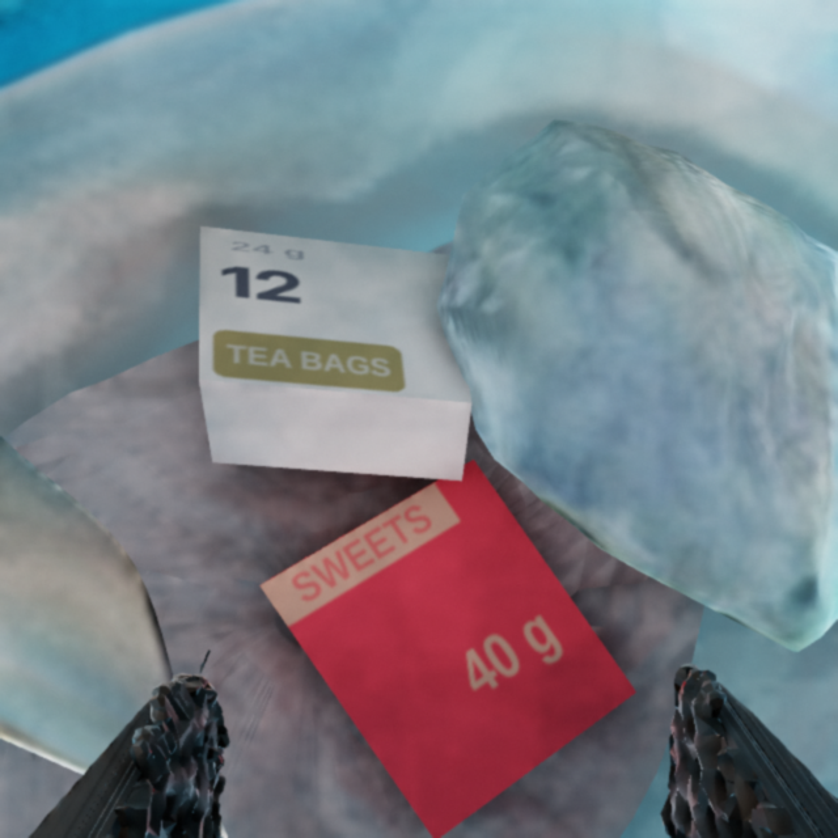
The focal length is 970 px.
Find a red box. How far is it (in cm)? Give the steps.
Position in the image: (490, 689)
Edges: (366, 521), (535, 765)
Size in the image = sqrt((535 - 366)**2 + (765 - 521)**2) = 297 px
Physical size ~ 6.2 cm
Distance from the camera = focal length * physical size / size in the image = 970 * 6.2 / 297 = 20.2 cm
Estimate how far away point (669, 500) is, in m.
0.19
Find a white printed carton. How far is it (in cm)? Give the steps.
Position in the image: (386, 382)
Edges: (199, 343), (456, 362)
Size in the image = sqrt((456 - 199)**2 + (362 - 343)**2) = 258 px
Physical size ~ 5.1 cm
Distance from the camera = focal length * physical size / size in the image = 970 * 5.1 / 258 = 19.2 cm
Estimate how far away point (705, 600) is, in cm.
18.7
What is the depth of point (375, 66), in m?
0.17
